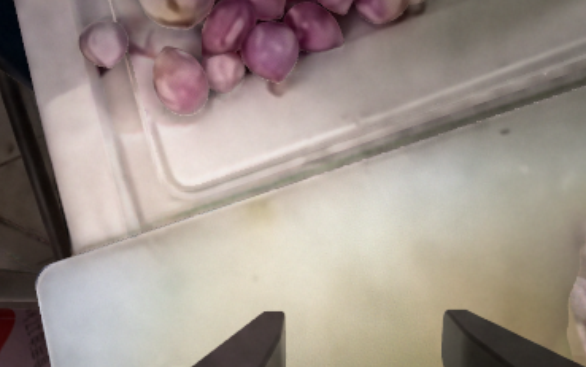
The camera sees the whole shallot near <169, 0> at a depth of 0.250 metres.
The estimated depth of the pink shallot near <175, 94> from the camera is 0.246 metres.
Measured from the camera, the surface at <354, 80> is 0.262 metres away.
